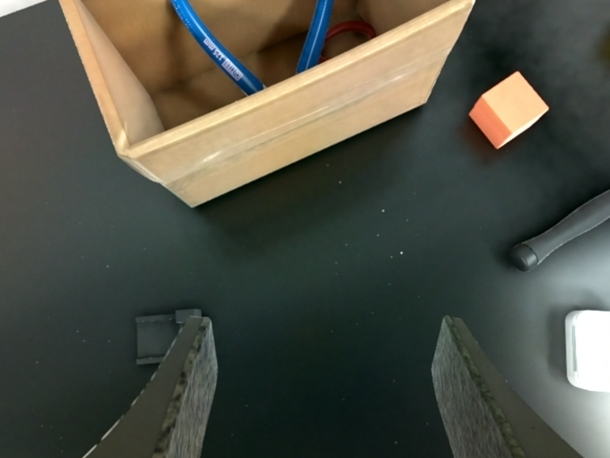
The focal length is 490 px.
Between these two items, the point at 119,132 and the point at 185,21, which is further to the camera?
the point at 185,21

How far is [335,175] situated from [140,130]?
0.495ft

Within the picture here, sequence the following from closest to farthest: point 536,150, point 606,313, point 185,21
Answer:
point 185,21 → point 606,313 → point 536,150

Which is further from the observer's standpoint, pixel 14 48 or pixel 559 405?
pixel 14 48

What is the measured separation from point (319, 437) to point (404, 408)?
0.203 feet

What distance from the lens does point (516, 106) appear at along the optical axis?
0.345 metres

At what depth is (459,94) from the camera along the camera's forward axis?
38.3 centimetres

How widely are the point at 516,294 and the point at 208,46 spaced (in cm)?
27.1

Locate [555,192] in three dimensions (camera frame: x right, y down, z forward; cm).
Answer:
(18.7, -2.7, 36.7)

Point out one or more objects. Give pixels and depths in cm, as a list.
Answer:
- black screwdriver (585, 220): 34.6 cm
- blue handled cutting pliers (195, 27): 30.0 cm
- orange block (514, 107): 34.5 cm
- red handled scissors (364, 27): 38.0 cm

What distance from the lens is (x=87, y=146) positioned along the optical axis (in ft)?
1.240

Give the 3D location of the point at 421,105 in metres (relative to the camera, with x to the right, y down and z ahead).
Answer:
(0.091, -0.096, 0.381)

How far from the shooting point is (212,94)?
1.245 feet

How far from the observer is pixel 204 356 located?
0.396 feet

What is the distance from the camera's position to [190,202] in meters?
0.348

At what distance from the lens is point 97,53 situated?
9.93 inches

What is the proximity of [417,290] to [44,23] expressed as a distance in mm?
362

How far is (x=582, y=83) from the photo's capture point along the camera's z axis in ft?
1.258
